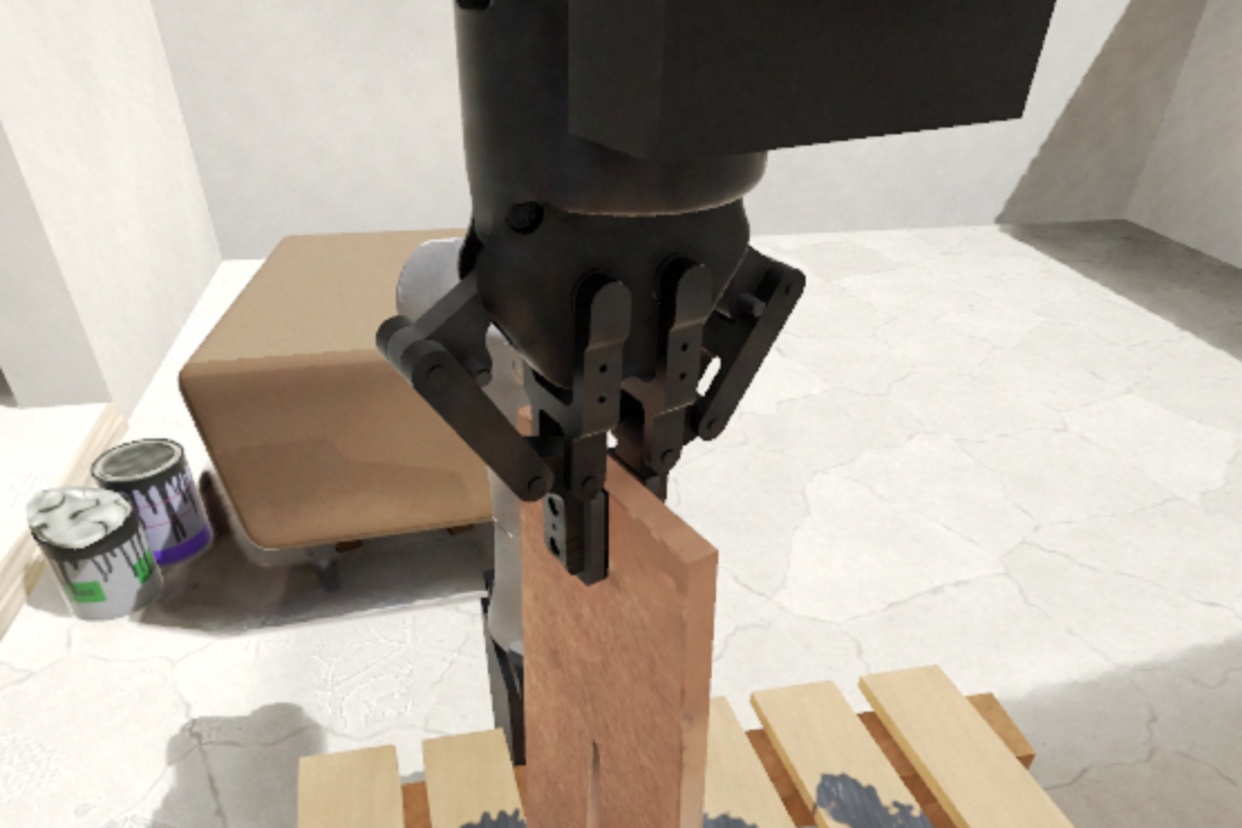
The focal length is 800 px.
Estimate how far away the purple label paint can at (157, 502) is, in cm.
163.7
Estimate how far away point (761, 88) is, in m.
0.120
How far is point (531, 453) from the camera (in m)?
0.217
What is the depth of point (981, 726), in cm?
79.1
